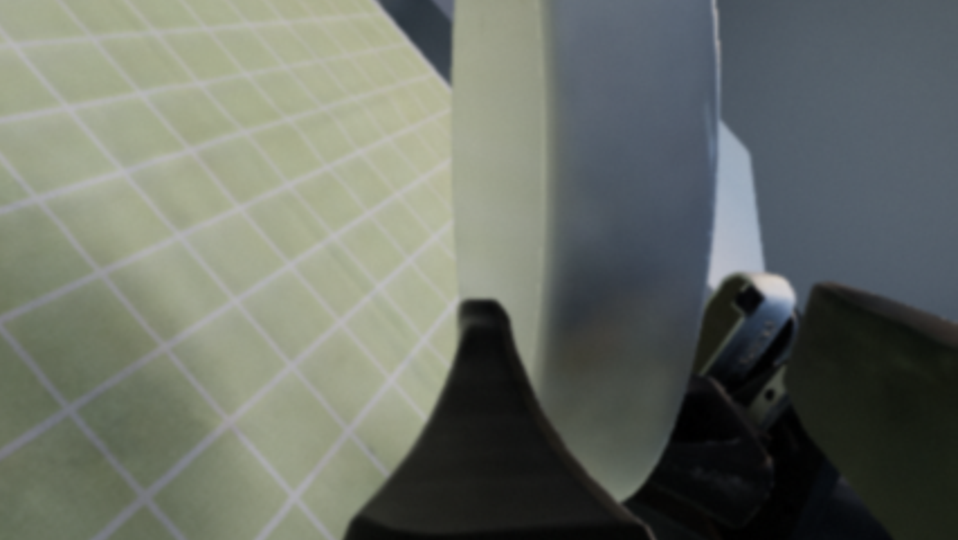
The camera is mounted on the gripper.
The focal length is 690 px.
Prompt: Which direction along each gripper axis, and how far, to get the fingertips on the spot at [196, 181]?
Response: 13.2 centimeters left; 5.0 centimeters down; 23.2 centimeters forward

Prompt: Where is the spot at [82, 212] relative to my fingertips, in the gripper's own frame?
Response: 16.5 centimeters left; 4.3 centimeters down; 17.0 centimeters forward

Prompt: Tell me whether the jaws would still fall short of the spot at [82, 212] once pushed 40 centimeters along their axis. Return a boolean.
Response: false

